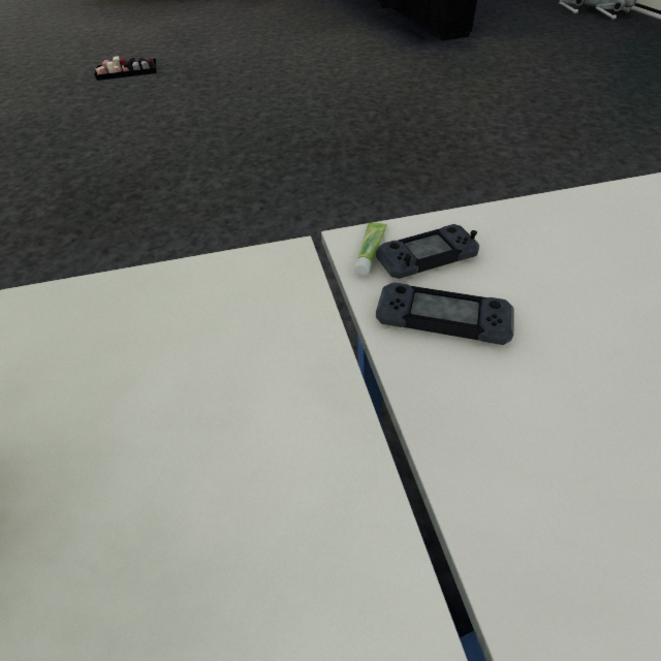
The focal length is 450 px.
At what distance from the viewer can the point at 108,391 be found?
643 mm

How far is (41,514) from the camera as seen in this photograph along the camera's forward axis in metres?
0.53

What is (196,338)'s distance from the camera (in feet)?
2.32

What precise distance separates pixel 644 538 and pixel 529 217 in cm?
61.2

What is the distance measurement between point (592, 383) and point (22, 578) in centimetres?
73.0

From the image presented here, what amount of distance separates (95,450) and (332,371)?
32.8 centimetres

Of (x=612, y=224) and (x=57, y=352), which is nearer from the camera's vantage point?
(x=57, y=352)

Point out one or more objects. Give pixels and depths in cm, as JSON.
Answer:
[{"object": "remote controller", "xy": [422, 251], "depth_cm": 79.8}]

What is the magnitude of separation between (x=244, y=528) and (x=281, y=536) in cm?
4.4

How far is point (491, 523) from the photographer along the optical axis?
50.2cm

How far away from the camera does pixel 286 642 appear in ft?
1.42

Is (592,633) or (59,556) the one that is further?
(59,556)

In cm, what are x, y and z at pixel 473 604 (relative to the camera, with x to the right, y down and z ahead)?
(14.3, 27.3, 44.9)

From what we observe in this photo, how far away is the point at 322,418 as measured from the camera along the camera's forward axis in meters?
0.60

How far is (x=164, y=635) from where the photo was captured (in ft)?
1.45

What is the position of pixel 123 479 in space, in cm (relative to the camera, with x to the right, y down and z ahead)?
(-25.4, 18.3, 55.2)

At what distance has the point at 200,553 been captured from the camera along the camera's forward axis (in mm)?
491

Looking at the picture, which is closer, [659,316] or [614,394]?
[614,394]
